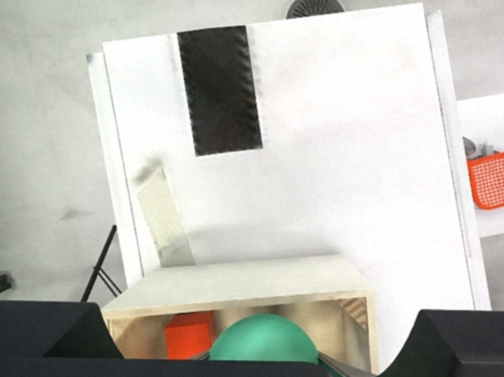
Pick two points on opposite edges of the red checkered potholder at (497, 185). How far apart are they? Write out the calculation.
Physical span ≈ 10.9 cm
Opposite edges: (491, 155), (502, 206)
Span in the image = √((502 − 491)² + (206 − 155)²) = 52 px
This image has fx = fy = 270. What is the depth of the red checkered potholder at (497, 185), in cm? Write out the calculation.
Depth = focal length × physical span / span in the image = 270 × 10.9 / 52 = 56.6 cm
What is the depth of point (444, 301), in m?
0.196
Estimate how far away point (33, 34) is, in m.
0.976
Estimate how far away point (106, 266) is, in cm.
99.4
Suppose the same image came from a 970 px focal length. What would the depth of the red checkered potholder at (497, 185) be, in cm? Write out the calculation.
Depth = focal length × physical span / span in the image = 970 × 10.9 / 52 = 203.3 cm
